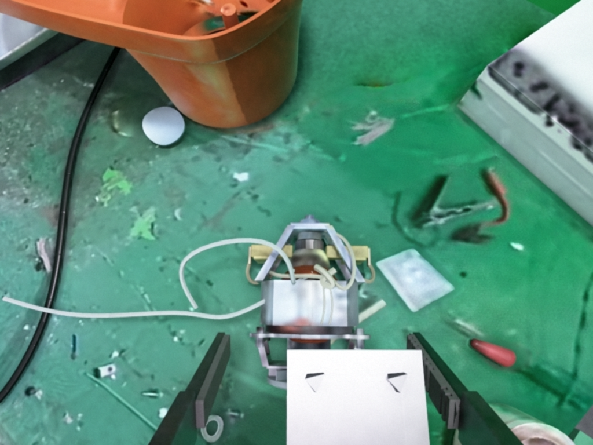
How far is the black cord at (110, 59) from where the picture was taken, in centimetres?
About 35.5cm from the camera.
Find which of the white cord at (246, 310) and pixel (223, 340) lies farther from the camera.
The white cord at (246, 310) is the more distant one.
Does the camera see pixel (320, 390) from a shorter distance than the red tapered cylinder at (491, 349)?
Yes.
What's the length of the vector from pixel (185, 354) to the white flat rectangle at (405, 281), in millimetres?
Best guess: 192mm.
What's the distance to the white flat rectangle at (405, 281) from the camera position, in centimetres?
Its depth is about 30.1cm.
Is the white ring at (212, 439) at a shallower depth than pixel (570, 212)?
Yes.
